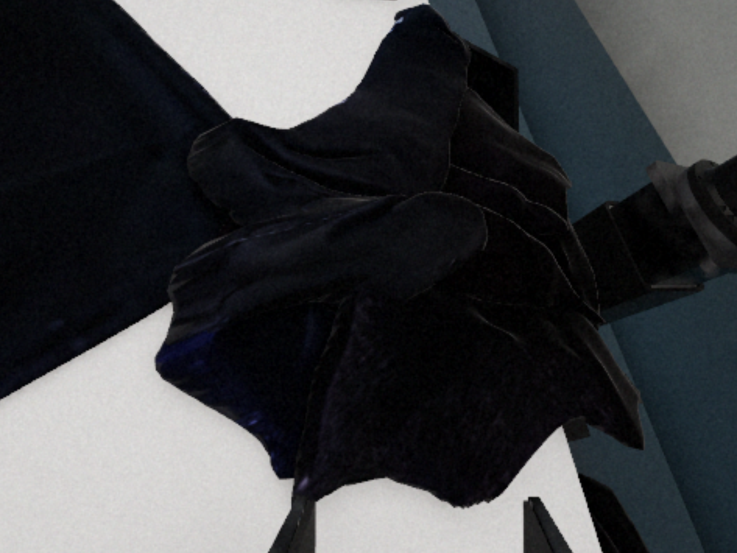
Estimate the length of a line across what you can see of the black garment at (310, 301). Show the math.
Actual size ≈ 42.9 cm
Endpoints: (155, 354), (568, 214)
Apparent size = √((568 - 155)² + (354 - 214)²) = 436 px
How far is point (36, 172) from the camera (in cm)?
30.0
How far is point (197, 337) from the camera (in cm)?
26.7
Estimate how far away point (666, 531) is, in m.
1.216
